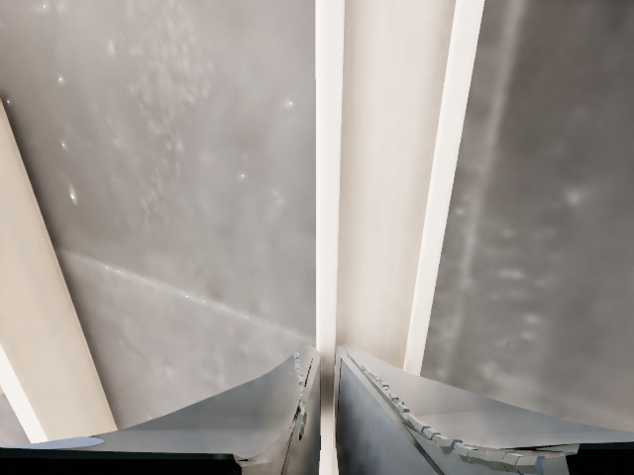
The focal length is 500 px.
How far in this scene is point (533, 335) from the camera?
0.447 ft

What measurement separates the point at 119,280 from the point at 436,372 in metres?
0.138

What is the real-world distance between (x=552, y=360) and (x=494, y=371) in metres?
0.017

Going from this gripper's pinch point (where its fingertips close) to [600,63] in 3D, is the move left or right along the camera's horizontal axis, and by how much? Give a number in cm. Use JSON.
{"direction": "right", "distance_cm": 5.3}

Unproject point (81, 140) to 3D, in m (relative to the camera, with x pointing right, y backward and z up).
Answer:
(-0.084, -0.178, 0.035)

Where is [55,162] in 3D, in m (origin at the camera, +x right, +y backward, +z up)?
(-0.100, -0.192, 0.029)

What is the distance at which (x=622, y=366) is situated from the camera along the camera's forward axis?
0.423ft

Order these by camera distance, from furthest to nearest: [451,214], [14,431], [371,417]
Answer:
[14,431]
[451,214]
[371,417]

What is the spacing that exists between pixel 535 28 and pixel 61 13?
0.134 metres

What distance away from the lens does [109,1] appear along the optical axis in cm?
14.1

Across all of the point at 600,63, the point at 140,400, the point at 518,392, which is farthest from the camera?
the point at 140,400

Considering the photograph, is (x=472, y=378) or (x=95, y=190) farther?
(x=95, y=190)

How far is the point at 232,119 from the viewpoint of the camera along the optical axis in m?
0.144

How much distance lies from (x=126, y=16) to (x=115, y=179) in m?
0.061

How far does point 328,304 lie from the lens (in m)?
0.083

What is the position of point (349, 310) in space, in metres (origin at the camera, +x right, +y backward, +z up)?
(0.006, -0.094, -0.014)

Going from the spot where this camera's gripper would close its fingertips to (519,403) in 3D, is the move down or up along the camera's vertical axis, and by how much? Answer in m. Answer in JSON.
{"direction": "down", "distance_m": 0.031}

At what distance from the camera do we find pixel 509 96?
0.107 metres

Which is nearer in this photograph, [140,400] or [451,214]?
[451,214]

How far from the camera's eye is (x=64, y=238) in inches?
8.59

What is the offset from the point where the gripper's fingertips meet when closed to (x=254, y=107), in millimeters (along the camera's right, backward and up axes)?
(-19, -42, 55)

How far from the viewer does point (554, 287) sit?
12.6cm

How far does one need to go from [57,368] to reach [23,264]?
6.2 centimetres

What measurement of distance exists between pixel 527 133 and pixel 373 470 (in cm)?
8.6

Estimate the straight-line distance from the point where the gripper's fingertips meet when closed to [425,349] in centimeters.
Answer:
7.0

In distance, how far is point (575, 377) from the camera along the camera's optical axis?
137mm

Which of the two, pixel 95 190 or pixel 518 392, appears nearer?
pixel 518 392
